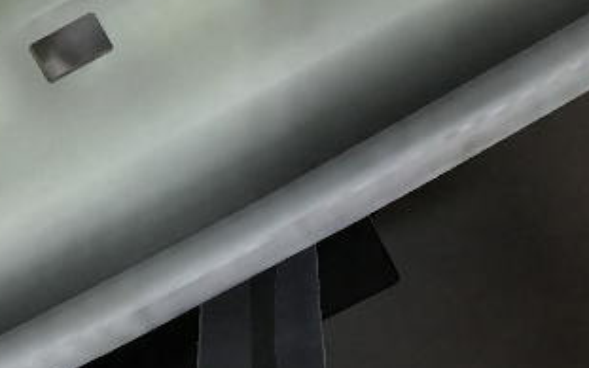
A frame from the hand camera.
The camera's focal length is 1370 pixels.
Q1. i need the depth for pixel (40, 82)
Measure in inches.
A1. Roughly 5.0in from the viewpoint.

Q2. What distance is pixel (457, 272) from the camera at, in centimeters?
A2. Approximately 107.0cm.

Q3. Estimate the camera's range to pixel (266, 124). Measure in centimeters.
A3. Estimated at 13.2cm.

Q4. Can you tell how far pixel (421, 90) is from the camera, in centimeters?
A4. Estimated at 13.2cm.

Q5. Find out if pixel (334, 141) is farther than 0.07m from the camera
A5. Yep.

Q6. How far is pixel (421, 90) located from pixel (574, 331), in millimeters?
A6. roughly 993mm

